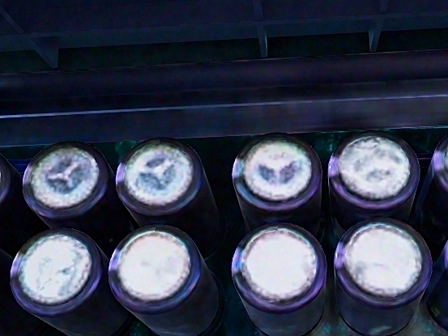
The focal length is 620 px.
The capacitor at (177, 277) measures 3.3 cm across.
